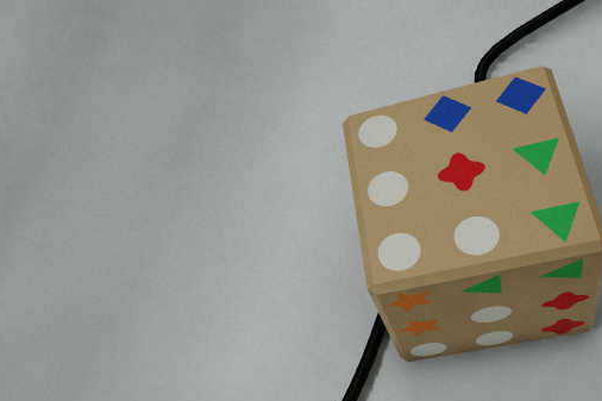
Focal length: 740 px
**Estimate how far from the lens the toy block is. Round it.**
~19 cm

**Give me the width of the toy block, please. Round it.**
~6 cm

